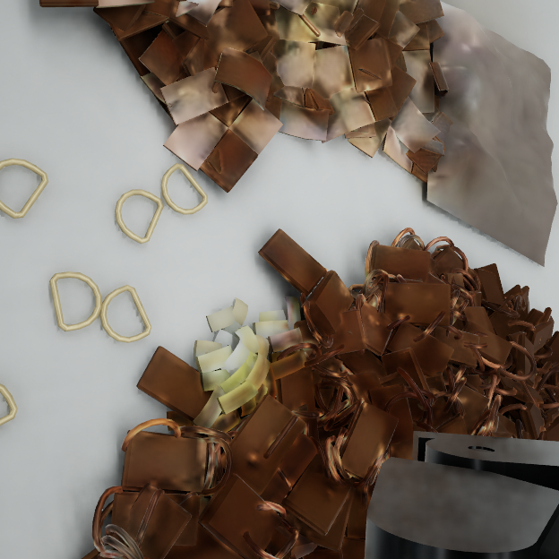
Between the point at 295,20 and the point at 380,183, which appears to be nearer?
the point at 295,20

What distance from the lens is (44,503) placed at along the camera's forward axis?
215 mm

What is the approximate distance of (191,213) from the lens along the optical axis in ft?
0.873

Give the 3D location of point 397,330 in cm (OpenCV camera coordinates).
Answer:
(5.4, 2.3, 29.5)

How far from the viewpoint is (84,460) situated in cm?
22.5

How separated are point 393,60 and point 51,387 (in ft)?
0.743

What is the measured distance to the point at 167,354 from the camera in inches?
9.72

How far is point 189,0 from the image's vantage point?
25.5 cm

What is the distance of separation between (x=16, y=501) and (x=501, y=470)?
0.187 meters

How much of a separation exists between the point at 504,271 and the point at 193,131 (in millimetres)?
228

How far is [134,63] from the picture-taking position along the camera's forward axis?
0.850ft

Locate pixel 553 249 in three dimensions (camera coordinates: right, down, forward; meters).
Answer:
(0.188, -0.021, 0.441)

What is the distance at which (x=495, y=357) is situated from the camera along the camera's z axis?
0.308 meters

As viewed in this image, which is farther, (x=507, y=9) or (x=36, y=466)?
(x=507, y=9)

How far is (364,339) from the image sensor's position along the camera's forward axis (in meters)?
0.281

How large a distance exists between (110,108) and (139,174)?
0.028 metres

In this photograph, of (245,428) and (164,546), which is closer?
(164,546)

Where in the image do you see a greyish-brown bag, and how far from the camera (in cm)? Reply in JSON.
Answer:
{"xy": [503, 120], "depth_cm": 40.1}
